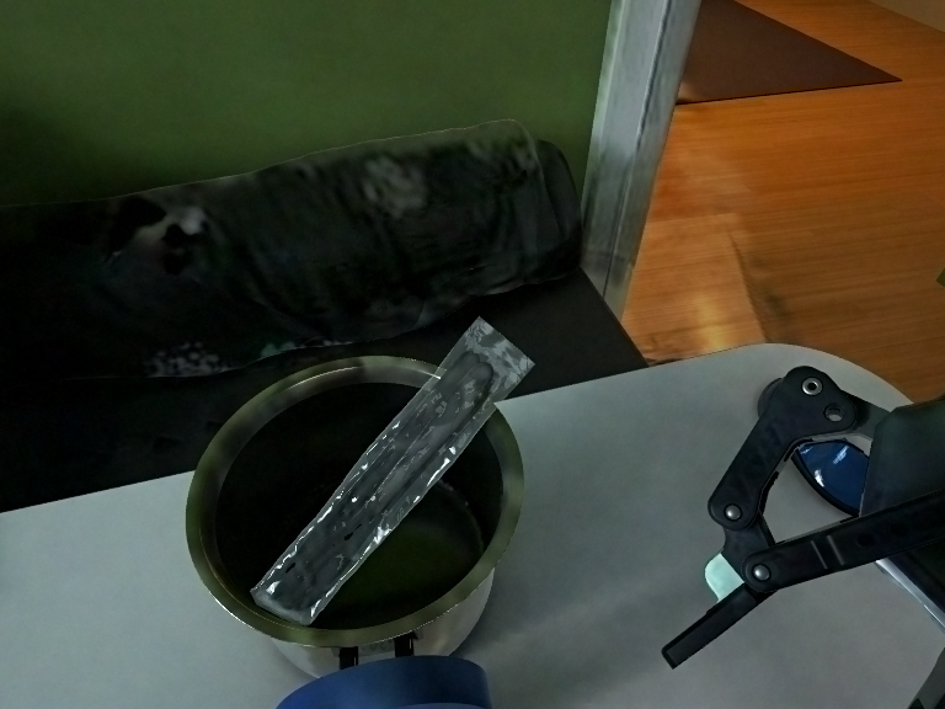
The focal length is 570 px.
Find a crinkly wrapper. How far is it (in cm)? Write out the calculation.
Location: (325, 560)
Opposite edges: (277, 615), (507, 339)
Apparent span = √((507 - 277)² + (615 - 339)²) = 359 px
Real span ≈ 20.4 cm
Distance from the camera = focal length · real span / apparent span = 570 · 20.4 / 359 = 32.4 cm
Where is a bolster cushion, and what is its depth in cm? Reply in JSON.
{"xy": [192, 276], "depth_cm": 71.1}
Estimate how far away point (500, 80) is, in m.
0.863
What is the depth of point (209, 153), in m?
0.824
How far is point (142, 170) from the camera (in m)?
0.816
